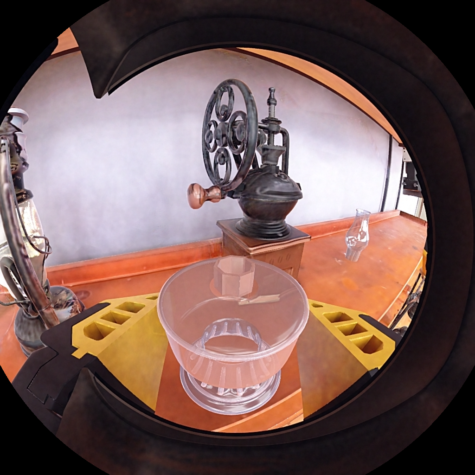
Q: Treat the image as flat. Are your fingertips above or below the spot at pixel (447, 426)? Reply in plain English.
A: In the image, the fingertips are above the spot at pixel (447, 426).
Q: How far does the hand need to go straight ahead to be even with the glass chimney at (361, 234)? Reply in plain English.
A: 19.9 centimeters from the fingertips.
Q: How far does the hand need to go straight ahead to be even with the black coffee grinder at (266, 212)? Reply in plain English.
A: 11.2 centimeters from the fingertips.
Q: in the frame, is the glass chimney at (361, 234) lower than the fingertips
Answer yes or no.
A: No.
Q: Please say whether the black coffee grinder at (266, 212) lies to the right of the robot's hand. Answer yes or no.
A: yes
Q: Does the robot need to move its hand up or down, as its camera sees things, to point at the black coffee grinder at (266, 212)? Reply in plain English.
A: It has to go up to point at the black coffee grinder at (266, 212).
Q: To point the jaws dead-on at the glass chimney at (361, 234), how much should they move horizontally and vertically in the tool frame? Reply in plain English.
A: In the end effector's frame, pointing the fingers straight at the glass chimney at (361, 234) calls for a shift of 22.7 centimeters right and 4.1 centimeters down.
